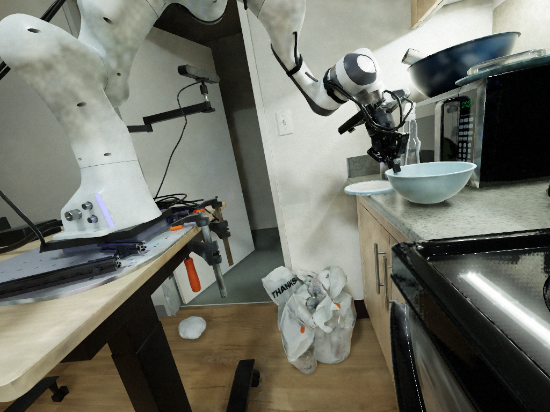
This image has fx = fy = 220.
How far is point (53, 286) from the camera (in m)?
0.347
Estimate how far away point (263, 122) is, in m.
1.075
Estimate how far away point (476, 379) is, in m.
0.142
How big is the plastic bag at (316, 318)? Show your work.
Actual span ≈ 41.0 cm
Edges: (307, 285), (330, 363)
Span in the image = √((330 - 307)² + (363 - 285)²) = 81 px
